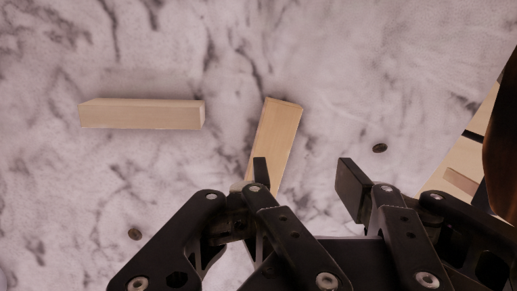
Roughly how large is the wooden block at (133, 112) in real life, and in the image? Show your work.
Actual size ≈ 7.8 cm
Endpoints: (78, 112), (204, 114)
Size in the image = √((204 − 78)² + (114 − 112)²) = 126 px
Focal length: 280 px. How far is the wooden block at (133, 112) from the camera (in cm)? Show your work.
Distance from the camera = focal length × actual size ÷ size in the image = 280 × 7.8 ÷ 126 = 17.3 cm
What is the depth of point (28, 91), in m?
0.195
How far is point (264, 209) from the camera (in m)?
0.098
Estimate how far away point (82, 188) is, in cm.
22.2
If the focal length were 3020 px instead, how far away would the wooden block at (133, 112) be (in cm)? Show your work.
Distance from the camera = focal length × actual size ÷ size in the image = 3020 × 7.8 ÷ 126 = 187.0 cm
